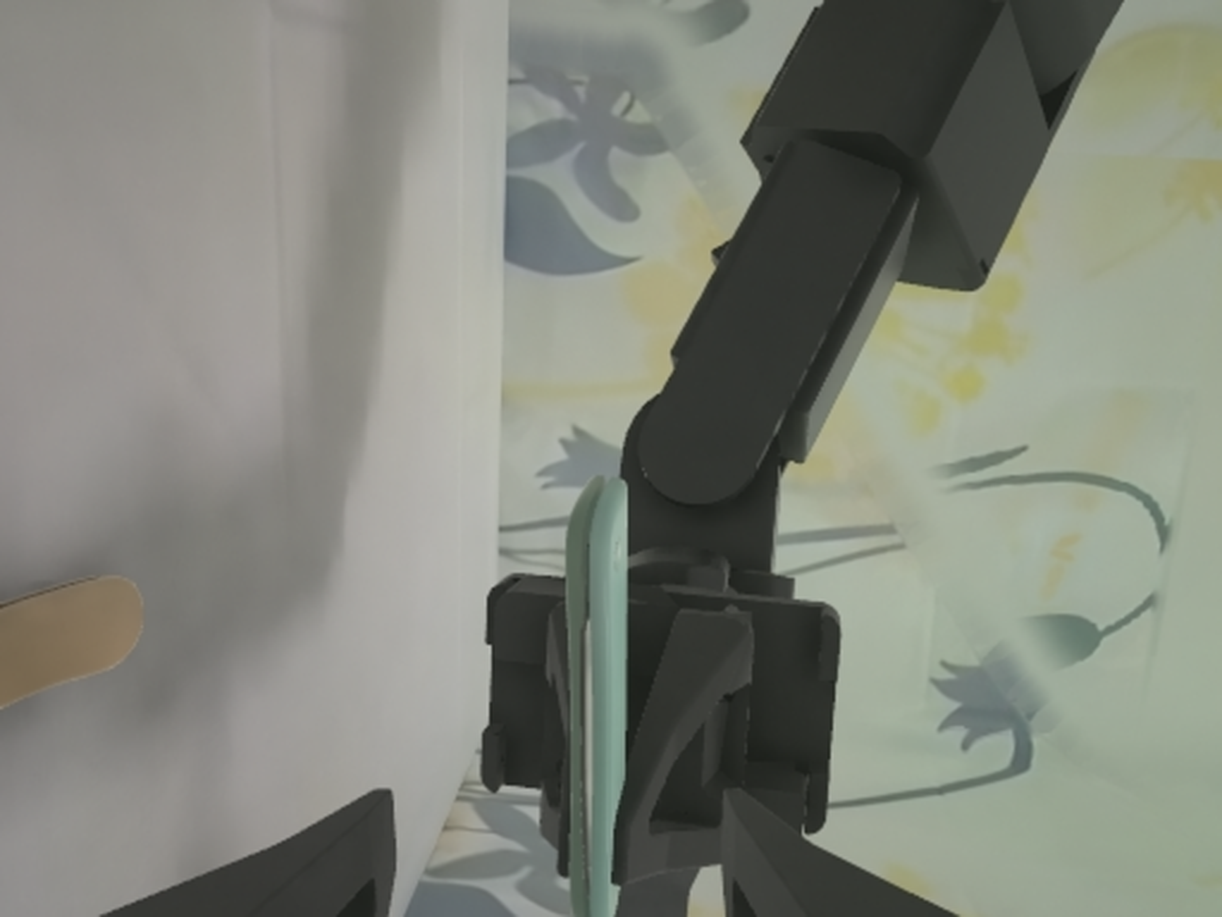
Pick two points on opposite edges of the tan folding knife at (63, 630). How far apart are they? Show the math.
Actual size ≈ 2.1 cm
Edge pixels: (49, 587), (79, 678)
Apparent size = √((79 − 49)² + (678 − 587)²) = 96 px
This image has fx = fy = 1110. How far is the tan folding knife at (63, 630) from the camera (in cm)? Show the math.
Depth = focal length × actual size ÷ apparent size = 1110 × 2.1 ÷ 96 = 24.3 cm
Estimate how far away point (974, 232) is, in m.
0.449
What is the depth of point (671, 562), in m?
0.347
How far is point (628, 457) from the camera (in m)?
0.403
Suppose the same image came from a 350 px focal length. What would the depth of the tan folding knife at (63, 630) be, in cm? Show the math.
Depth = focal length × actual size ÷ apparent size = 350 × 2.1 ÷ 96 = 7.7 cm
